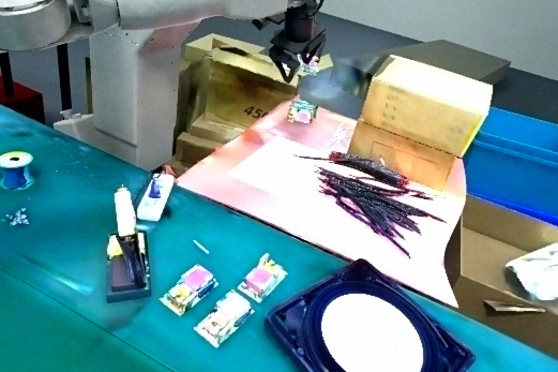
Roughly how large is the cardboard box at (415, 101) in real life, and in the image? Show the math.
Physical size ≈ 30.0 cm
Opposite edges: (369, 86), (481, 123)
Apparent size = sqrt((481 - 369)^2 + (123 - 86)^2) = 118 px
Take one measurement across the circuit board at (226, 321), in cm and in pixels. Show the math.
Physical size ≈ 4.7 cm
Opposite edges: (214, 308), (235, 330)
Apparent size = sqrt((235 - 214)^2 + (330 - 308)^2) = 30 px
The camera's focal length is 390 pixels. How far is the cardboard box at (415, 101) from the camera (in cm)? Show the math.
Distance = focal length * physical size / apparent size = 390 * 30.0 / 118 = 99.2 cm
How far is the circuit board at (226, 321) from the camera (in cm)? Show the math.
Distance = focal length * physical size / apparent size = 390 * 4.7 / 30 = 61.1 cm
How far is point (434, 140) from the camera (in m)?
1.061
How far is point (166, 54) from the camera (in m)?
1.086
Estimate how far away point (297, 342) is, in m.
0.596
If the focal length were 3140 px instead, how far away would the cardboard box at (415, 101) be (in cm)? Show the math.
Distance = focal length * physical size / apparent size = 3140 * 30.0 / 118 = 798.3 cm
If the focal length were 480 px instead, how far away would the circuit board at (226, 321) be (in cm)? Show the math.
Distance = focal length * physical size / apparent size = 480 * 4.7 / 30 = 75.2 cm
